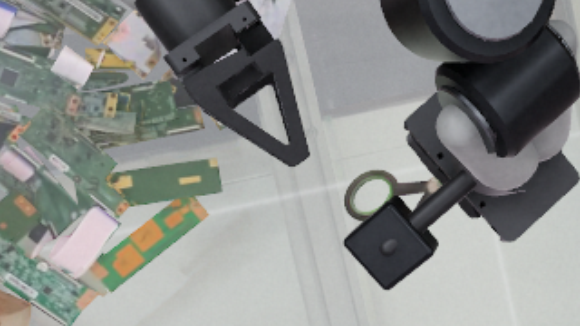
Input: Tell me how far it is between the surface at <44, 78> and the surface at <522, 4>. Give it in cm.
Output: About 59.6cm
Input: How far away from the viewer does the surface at <522, 4> sit in cm?
Output: About 32.0cm
Input: What's the range from the camera to the surface at <118, 51> in cm?
Output: About 82.6cm
Input: Need depth of the surface at <89, 225> from the camera. Give it in cm.
Output: About 80.8cm
Input: From where this photo was taken, how far away is the surface at <448, 80> in cm?
Output: About 37.2cm
